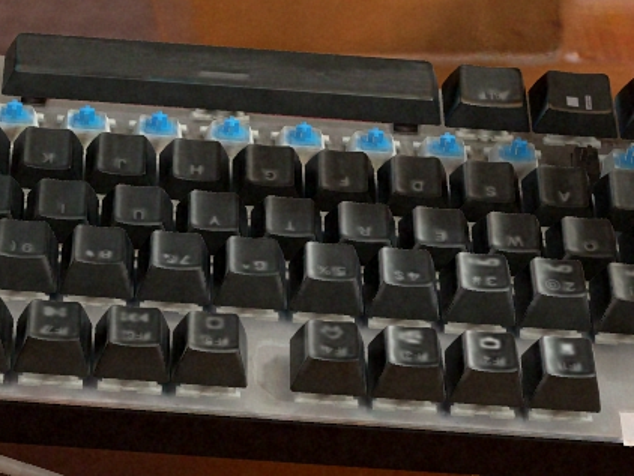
The span of the black alt keycap seen at (501, 92) from edge to edge is 1 inch.
The longest measurement of the black space bar keycap seen at (286, 80) is around 5 inches.
Along the camera's viewing axis, the black space bar keycap seen at (286, 80) is 31 inches out.
